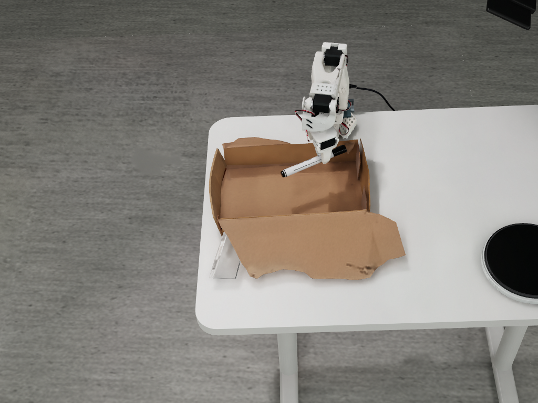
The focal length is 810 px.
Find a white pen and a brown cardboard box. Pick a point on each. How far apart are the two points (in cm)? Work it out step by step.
White pen: pixel (288, 171), depth ≈ 164.7 cm
Brown cardboard box: pixel (306, 232), depth ≈ 159.5 cm
Offset across the image ≈ 12.5 cm
Depth offset = 164.7 − 159.5 = 5.2 cm
Distance = √(offset across the image² + depth offset²) = √(12.5² + 5.2²) = 13.5 cm
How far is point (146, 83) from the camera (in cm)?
303.3
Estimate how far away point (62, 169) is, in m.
2.783
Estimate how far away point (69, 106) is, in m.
2.973
